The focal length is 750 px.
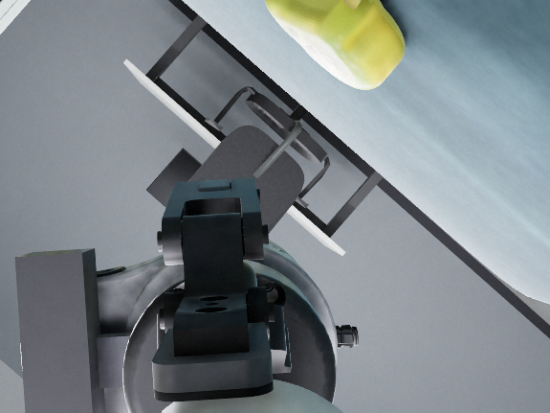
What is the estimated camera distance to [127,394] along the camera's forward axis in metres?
0.255

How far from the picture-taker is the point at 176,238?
17.6 centimetres

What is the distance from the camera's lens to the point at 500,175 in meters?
0.501

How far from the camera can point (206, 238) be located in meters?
0.176

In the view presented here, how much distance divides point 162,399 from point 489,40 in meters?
0.257

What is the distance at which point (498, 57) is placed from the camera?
0.343 metres

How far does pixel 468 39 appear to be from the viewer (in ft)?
1.153

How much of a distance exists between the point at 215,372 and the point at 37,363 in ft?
0.543

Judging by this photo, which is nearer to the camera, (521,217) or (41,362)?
(41,362)

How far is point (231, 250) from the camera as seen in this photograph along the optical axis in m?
0.176

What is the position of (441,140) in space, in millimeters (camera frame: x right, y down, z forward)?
(118, -47, 535)

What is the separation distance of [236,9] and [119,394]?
0.443 metres

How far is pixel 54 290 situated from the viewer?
10.83 inches

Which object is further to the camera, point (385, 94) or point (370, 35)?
point (385, 94)

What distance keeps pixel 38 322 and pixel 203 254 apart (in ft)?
0.416

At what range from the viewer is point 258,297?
0.173 meters

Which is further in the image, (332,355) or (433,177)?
(433,177)

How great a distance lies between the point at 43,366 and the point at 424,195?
541 mm

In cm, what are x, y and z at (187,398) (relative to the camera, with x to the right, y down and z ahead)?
(-1.6, 3.4, 13.2)

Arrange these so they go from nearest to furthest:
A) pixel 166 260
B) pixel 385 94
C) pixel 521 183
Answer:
1. pixel 166 260
2. pixel 521 183
3. pixel 385 94

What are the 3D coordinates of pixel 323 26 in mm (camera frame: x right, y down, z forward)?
(25, -92, 382)

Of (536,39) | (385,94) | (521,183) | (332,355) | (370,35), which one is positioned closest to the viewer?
(332,355)

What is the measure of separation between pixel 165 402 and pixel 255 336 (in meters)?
0.113
